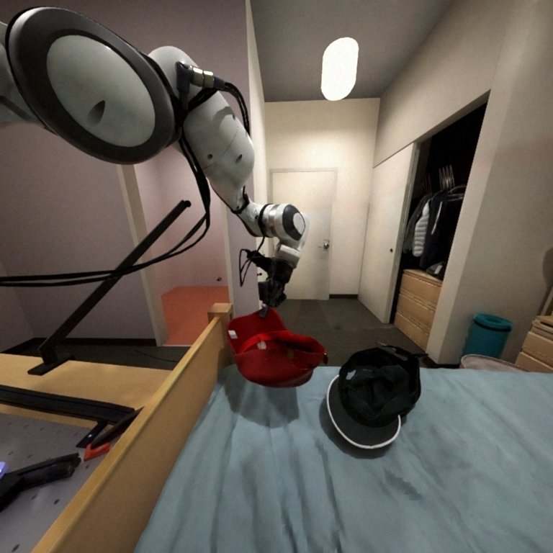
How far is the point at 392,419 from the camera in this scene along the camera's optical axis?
0.378 meters

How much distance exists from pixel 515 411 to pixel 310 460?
20.07 inches

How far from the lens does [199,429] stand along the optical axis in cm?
36.4

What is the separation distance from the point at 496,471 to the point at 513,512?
1.96 inches

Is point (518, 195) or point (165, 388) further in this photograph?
point (518, 195)

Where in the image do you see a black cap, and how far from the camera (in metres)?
(372, 418), 0.399 metres

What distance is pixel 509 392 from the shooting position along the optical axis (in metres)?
0.452

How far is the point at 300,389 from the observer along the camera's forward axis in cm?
47.6

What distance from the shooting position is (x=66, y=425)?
364 millimetres

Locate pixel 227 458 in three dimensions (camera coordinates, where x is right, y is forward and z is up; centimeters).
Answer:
(-9.2, 32.5, -33.9)

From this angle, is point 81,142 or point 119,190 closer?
point 81,142

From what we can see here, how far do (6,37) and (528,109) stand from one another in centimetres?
205.4

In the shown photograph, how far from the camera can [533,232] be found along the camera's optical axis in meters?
1.191

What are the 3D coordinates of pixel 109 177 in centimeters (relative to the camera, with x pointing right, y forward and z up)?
(-142.8, 148.7, 84.5)

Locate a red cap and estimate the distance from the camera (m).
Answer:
(252, 339), 0.490 m

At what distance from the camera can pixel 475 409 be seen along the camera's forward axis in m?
0.416

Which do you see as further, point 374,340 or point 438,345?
point 374,340

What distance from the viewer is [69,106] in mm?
141

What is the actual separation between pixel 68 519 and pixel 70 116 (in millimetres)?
359
